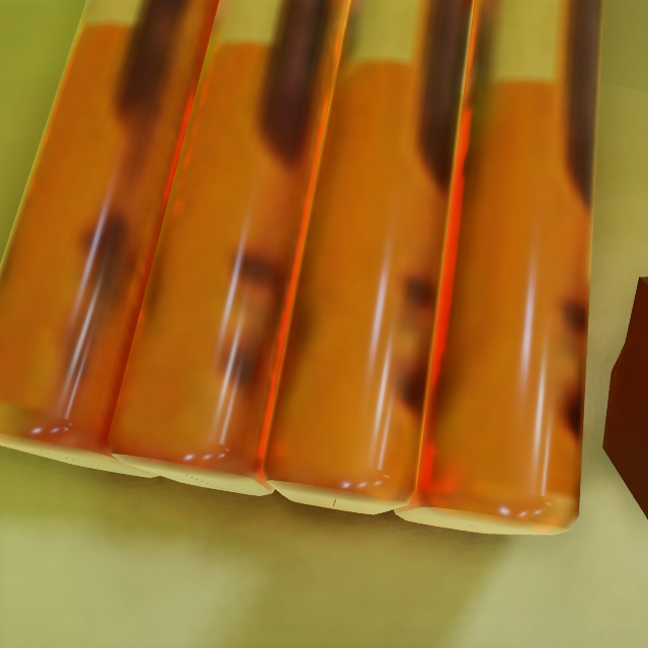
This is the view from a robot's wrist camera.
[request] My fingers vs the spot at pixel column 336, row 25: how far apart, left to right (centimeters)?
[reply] right: 0.7
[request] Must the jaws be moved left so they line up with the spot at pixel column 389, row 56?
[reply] No.
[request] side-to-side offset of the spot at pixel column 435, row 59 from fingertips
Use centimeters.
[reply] right: 1.8
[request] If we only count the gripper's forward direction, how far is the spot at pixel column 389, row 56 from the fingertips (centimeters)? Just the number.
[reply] 0.6
